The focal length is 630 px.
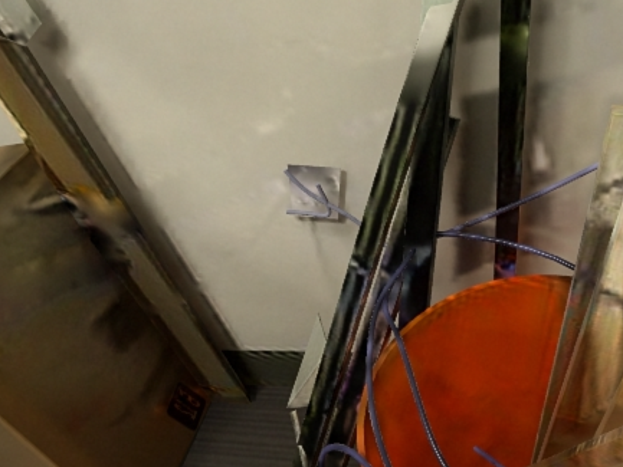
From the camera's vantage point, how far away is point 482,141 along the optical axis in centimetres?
65.6

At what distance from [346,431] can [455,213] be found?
28.4cm

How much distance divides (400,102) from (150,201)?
442 mm

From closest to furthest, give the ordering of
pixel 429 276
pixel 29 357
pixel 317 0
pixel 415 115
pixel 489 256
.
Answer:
pixel 415 115, pixel 317 0, pixel 429 276, pixel 489 256, pixel 29 357

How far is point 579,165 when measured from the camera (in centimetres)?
64.1

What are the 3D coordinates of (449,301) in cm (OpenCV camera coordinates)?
(14.2, 6.9, 63.6)

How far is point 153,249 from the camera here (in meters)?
0.889

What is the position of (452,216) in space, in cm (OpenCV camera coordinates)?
(16.9, -2.1, 73.9)

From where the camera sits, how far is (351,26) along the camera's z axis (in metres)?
0.613

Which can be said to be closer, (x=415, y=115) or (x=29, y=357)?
(x=415, y=115)

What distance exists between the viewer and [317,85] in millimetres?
672

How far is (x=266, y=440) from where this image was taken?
3.415ft

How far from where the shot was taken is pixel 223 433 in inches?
42.66

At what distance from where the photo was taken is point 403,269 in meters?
0.633

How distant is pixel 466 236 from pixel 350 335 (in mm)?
160

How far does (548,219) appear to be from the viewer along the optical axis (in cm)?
69.9

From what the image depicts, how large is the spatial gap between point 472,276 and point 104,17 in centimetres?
52.8

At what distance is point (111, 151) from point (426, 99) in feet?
1.494

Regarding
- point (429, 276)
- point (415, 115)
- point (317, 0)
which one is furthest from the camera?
point (429, 276)

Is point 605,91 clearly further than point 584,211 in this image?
No

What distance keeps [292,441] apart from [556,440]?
18.16 inches

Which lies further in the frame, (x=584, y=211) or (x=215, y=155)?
(x=215, y=155)

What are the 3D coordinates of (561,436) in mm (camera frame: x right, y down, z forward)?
(280, 227, 683)
